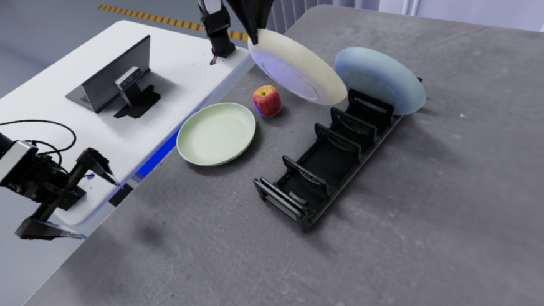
How much extra depth does the red apple at (270, 106) have over the blue plate at (354, 66)?
1) 26.0 inches 2) 5.7 inches 3) 12.2 inches 4) 2.7 inches
2)
How far is the black plate rack at (346, 146) from where the picture was taken?
1) 12.0 inches 2) 41.3 inches 3) 76.6 inches 4) 22.2 inches
4)
need distance the red apple at (270, 106) to the white plate at (316, 72)
1) 6.3 inches 2) 4.0 inches 3) 15.9 inches 4) 10.0 inches
4)
Camera-to-white plate at (316, 72) range?
1) 37.5 inches 2) 58.7 inches 3) 15.4 inches 4) 24.0 inches
3)
